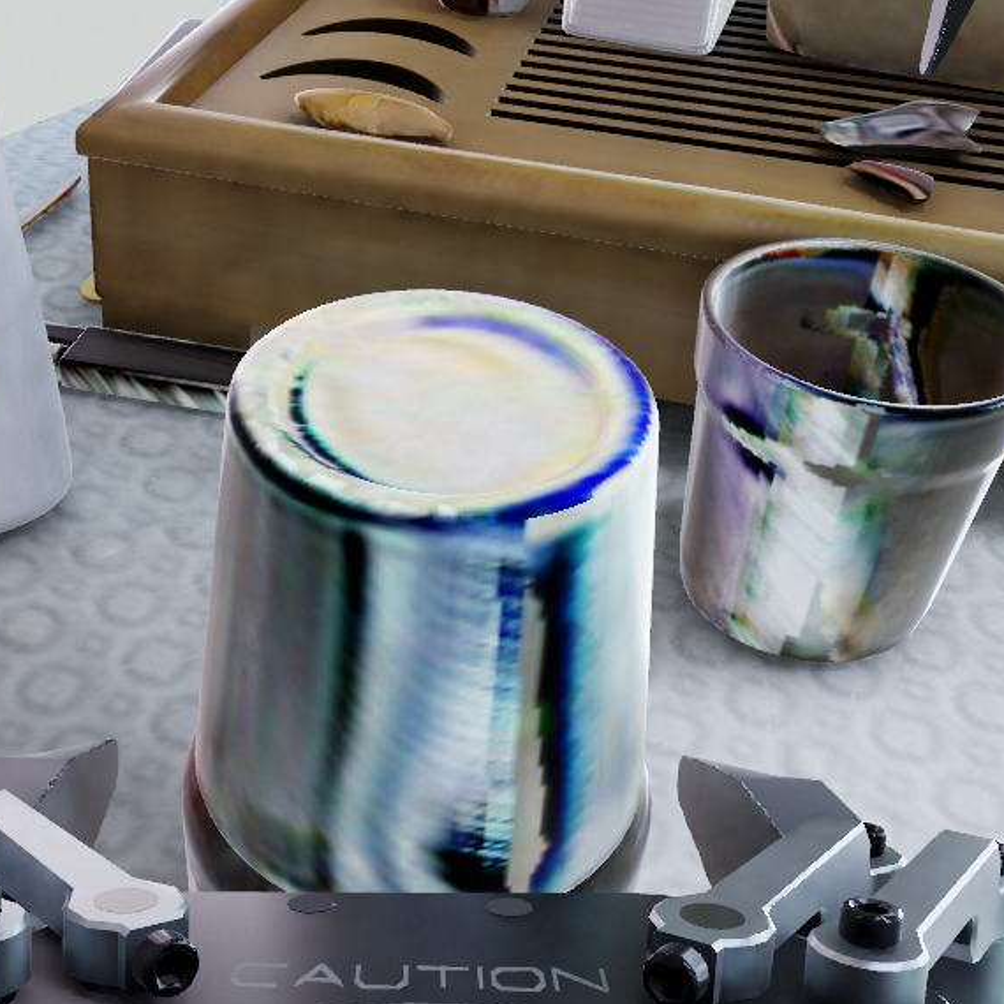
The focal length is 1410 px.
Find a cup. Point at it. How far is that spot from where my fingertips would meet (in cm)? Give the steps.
Where the fingertips would meet: at (398, 751), depth: about 23.8 cm
Cup: at (879, 460), depth: about 27.3 cm
Forward = object depth - fingertip depth = 27.3 - 23.8 = 3.5 cm
Right of the fingertips: about 9.3 cm
Down from the fingertips: about -5.3 cm
Straight-line distance = sqrt(forward^2 + right^2 + down^2) = sqrt(3.5^2 + 9.3^2 + (-5.3)^2) = 11.3 cm
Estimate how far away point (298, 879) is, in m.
0.196
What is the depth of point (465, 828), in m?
0.185
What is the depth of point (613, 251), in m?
0.346
